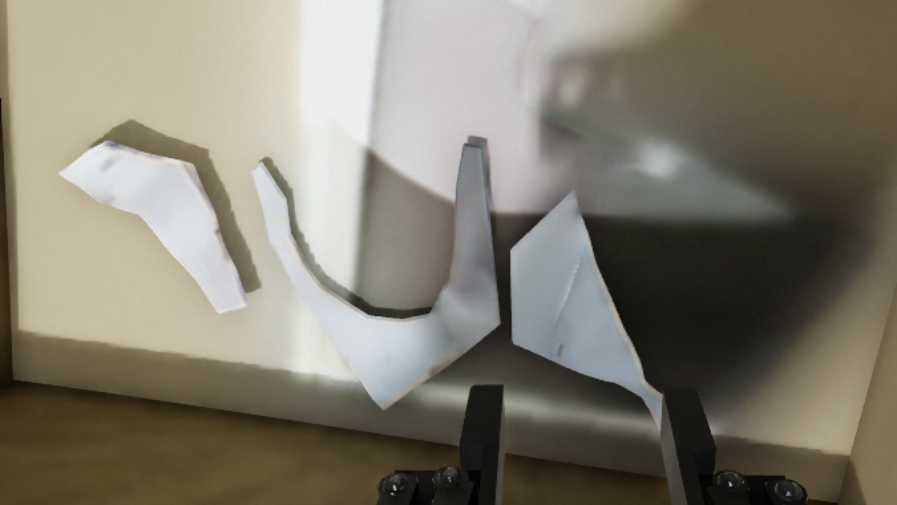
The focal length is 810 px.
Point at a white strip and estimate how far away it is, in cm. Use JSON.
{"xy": [184, 215], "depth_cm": 27.5}
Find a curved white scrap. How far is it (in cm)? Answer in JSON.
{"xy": [463, 312], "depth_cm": 28.5}
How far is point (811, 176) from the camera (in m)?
0.270
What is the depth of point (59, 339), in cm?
30.2
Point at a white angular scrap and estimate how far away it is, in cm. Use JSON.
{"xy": [544, 315], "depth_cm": 28.3}
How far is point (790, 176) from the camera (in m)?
0.271
